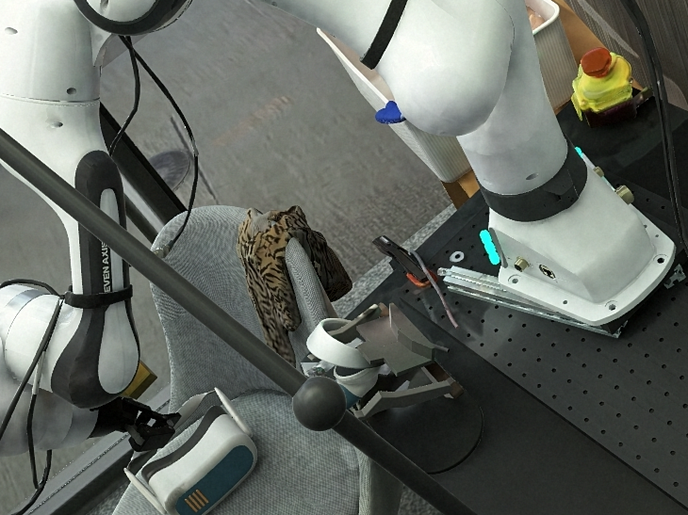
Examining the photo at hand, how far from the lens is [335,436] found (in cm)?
176.7

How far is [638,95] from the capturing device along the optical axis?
1.468m

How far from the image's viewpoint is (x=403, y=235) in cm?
267.1

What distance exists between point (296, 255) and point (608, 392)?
51.7 centimetres

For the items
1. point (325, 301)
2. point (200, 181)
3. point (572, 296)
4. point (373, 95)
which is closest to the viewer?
point (572, 296)

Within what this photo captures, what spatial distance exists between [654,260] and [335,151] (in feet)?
6.017

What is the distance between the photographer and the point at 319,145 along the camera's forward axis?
9.985 feet

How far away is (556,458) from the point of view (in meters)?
1.190

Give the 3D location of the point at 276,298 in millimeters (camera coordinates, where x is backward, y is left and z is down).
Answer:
(-1595, 98, 60)

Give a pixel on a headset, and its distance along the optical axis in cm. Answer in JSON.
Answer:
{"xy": [178, 488], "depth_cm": 170.0}

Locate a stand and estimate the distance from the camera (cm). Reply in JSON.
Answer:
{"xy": [434, 426], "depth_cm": 128.1}

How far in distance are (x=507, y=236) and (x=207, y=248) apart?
1.999ft

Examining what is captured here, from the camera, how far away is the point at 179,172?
3.250 m

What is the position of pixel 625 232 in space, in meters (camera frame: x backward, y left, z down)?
(-1.198, -0.311, -0.028)

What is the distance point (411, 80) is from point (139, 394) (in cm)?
48.8

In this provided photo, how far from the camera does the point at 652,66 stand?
3.783 feet

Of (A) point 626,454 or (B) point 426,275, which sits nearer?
(A) point 626,454

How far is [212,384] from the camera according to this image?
1913 millimetres

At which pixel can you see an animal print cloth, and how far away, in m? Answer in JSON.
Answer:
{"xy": [270, 291], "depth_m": 1.595}

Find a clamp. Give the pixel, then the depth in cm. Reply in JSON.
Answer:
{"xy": [392, 248], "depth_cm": 145.1}

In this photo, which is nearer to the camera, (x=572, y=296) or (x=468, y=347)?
(x=572, y=296)
